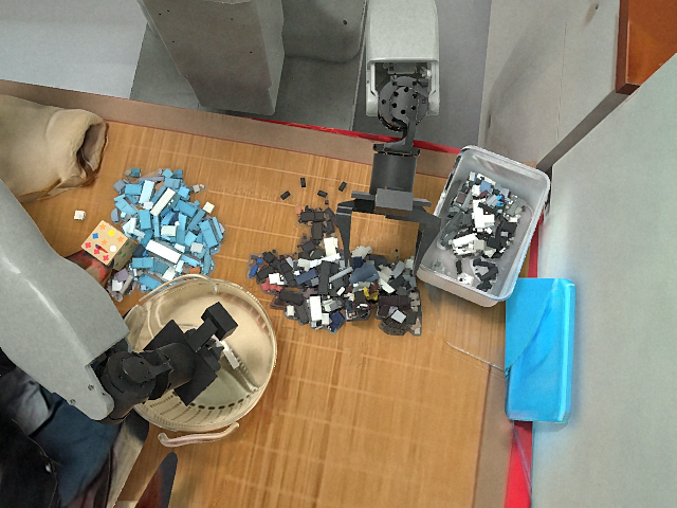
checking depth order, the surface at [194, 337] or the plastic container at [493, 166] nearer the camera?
the surface at [194, 337]
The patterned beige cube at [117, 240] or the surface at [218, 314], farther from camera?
the patterned beige cube at [117, 240]
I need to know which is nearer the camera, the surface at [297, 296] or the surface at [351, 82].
the surface at [297, 296]
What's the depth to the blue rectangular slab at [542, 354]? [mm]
824 millimeters
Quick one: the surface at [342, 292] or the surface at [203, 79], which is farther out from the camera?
the surface at [203, 79]
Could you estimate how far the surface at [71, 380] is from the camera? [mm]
596 millimeters
